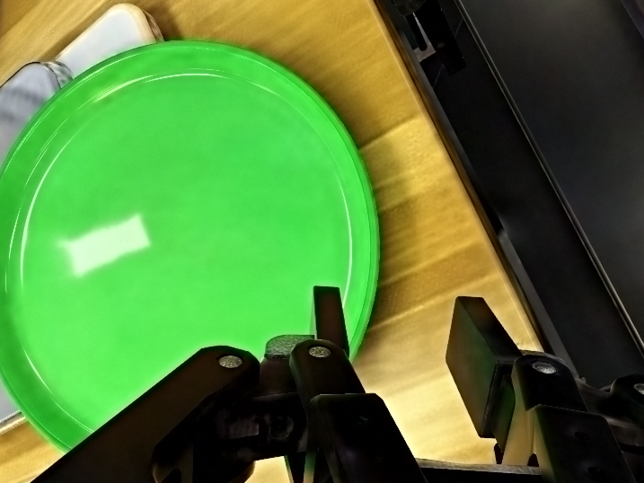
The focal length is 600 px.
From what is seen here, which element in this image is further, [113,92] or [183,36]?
[183,36]

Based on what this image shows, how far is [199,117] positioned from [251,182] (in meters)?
0.04

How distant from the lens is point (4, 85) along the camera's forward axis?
0.29m

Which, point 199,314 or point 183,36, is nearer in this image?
point 199,314

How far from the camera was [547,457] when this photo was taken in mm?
93

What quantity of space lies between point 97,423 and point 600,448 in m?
0.20

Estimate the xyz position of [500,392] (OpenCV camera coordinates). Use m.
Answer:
(0.040, 0.034, 0.136)

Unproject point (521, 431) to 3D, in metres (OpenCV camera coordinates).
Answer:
(0.037, 0.035, 0.112)

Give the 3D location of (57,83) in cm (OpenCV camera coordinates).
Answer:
(-12.2, -7.2, 27.3)

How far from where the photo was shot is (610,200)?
20.6 centimetres

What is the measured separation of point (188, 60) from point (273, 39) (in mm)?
38

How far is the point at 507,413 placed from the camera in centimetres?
13.1

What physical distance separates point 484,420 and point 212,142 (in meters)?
0.16

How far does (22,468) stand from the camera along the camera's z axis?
0.994ft

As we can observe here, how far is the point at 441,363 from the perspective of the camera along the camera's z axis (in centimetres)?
22.4

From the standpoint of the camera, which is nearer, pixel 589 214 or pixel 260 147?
pixel 589 214

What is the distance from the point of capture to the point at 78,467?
0.08 m

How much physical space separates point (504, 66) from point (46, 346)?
0.21 m

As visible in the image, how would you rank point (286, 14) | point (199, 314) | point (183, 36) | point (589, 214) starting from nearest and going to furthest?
point (589, 214), point (199, 314), point (286, 14), point (183, 36)

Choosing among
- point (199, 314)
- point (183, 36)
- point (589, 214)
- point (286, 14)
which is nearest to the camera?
point (589, 214)

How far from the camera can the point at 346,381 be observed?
11.2cm

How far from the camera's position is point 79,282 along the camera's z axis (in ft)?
0.81

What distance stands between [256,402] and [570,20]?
0.574 feet
